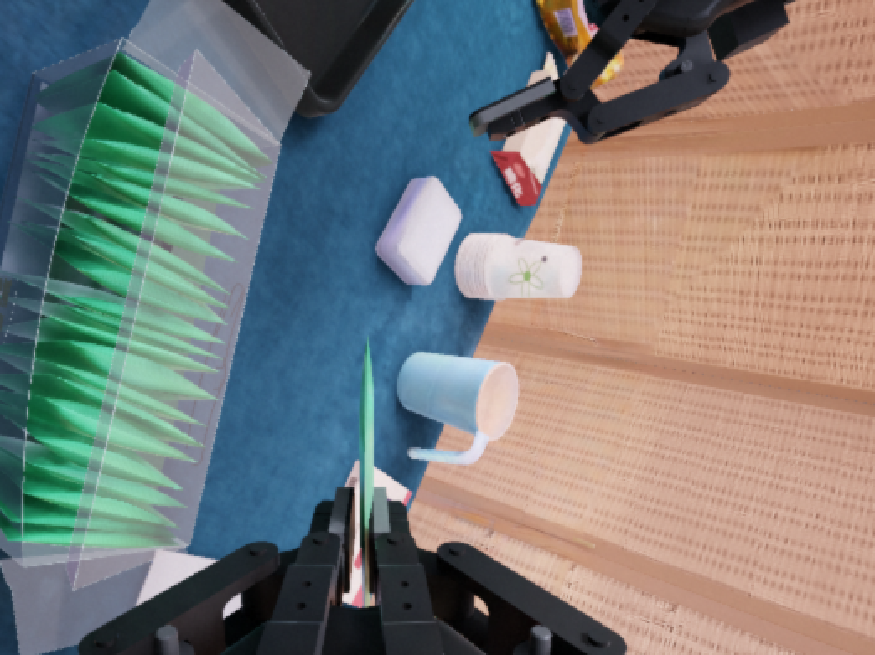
Q1. Is the separation between the light blue pitcher seen at column 490, row 409 and the tool tip below 0.9 meters? Return a boolean.
A1. True

Q2. Is the separation between the white rounded block seen at column 424, row 218 and the tool tip below 0.9 meters? Return a boolean.
A2. True

